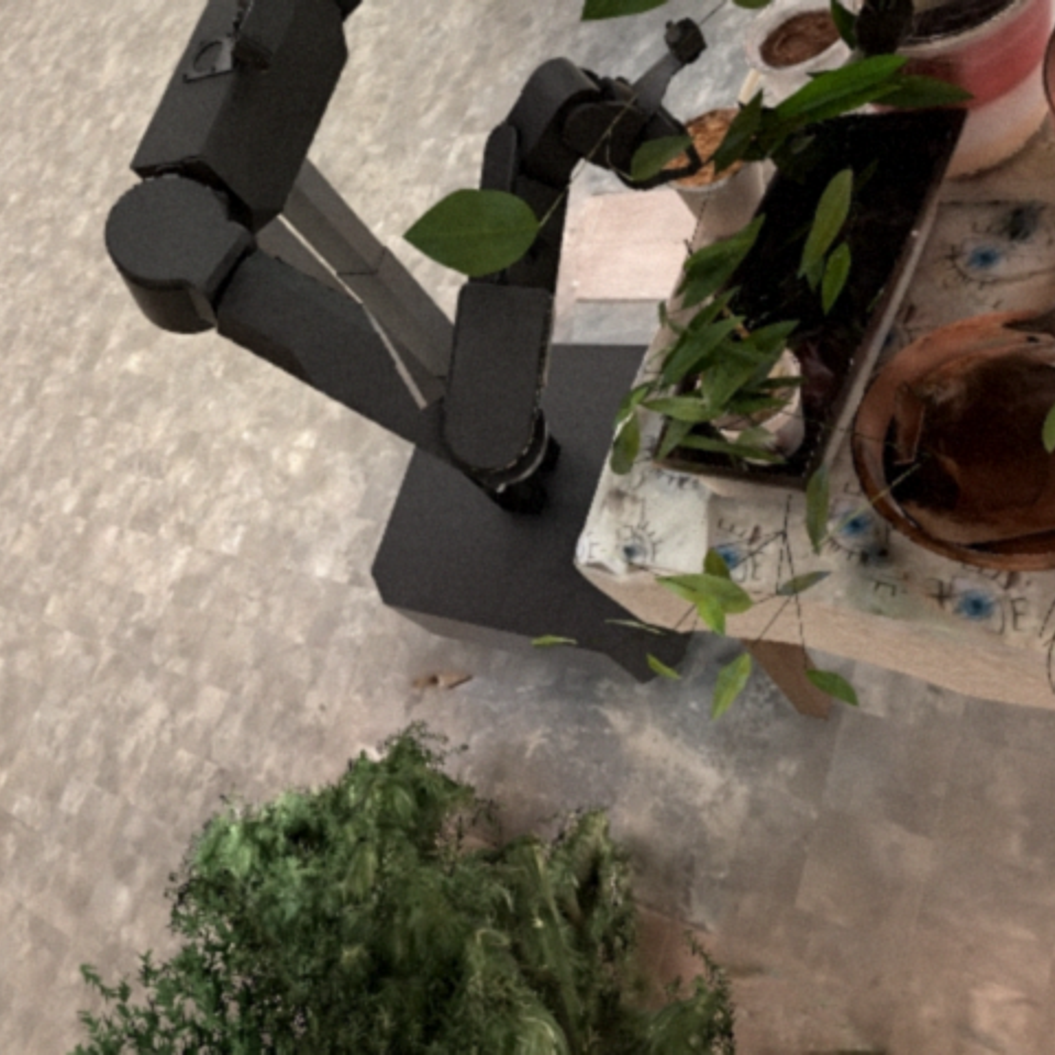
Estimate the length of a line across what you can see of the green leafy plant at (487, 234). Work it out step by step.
Real span ≈ 8.6 cm
Opposite edges: (429, 208), (524, 251)
Span in the image = √((524 − 429)² + (251 − 208)²) = 104 px
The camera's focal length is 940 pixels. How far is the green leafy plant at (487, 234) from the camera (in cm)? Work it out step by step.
Distance from the camera = focal length × real span / span in the image = 940 × 8.6 / 104 = 77.7 cm
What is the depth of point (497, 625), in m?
1.727
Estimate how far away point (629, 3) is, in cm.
82.2
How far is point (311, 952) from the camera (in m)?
1.290
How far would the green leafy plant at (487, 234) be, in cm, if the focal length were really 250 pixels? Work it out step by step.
Distance from the camera = focal length × real span / span in the image = 250 × 8.6 / 104 = 20.7 cm
